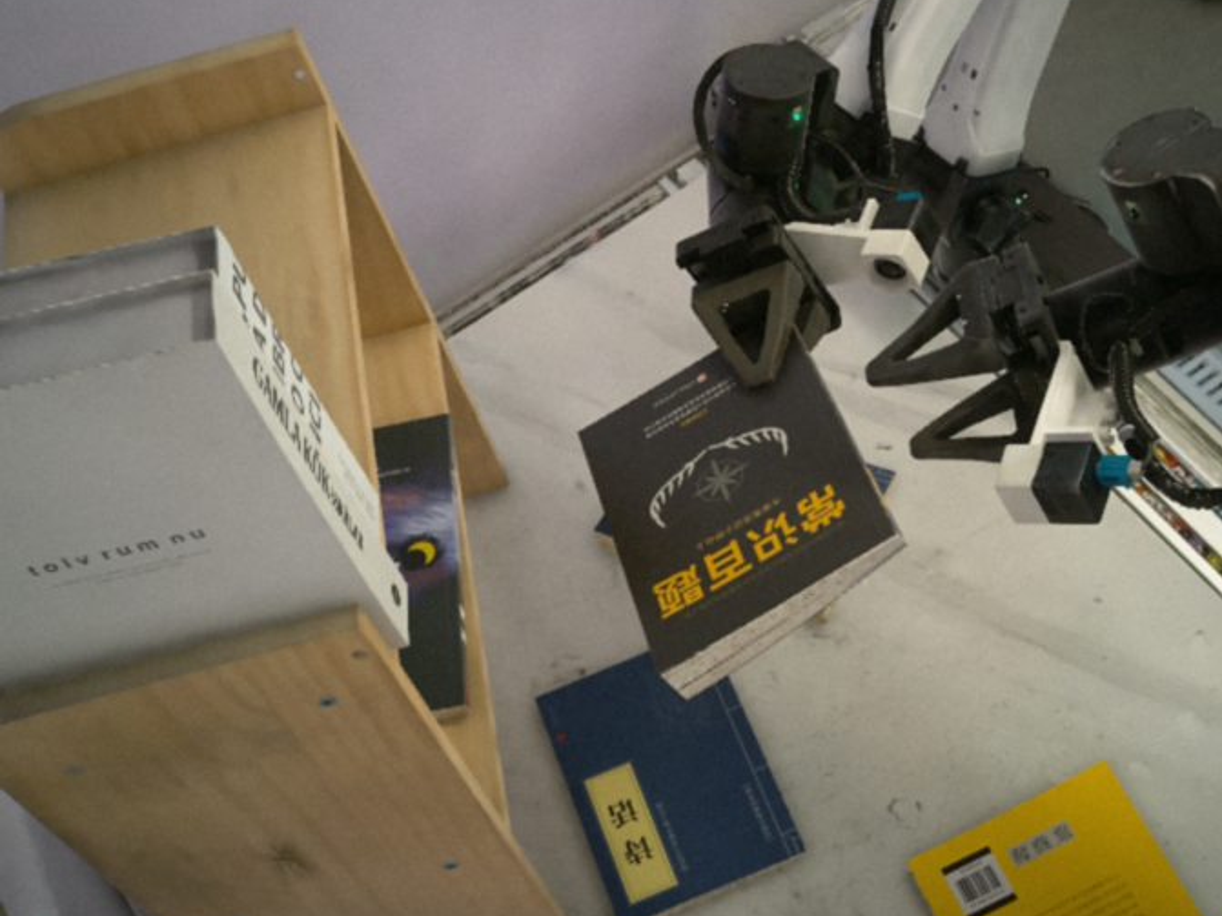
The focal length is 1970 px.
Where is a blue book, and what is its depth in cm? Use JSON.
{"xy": [647, 818], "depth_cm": 131.3}
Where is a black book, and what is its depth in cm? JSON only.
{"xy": [749, 516], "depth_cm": 106.8}
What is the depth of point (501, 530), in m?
1.473
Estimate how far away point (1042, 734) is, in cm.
130.7
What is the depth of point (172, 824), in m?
1.001
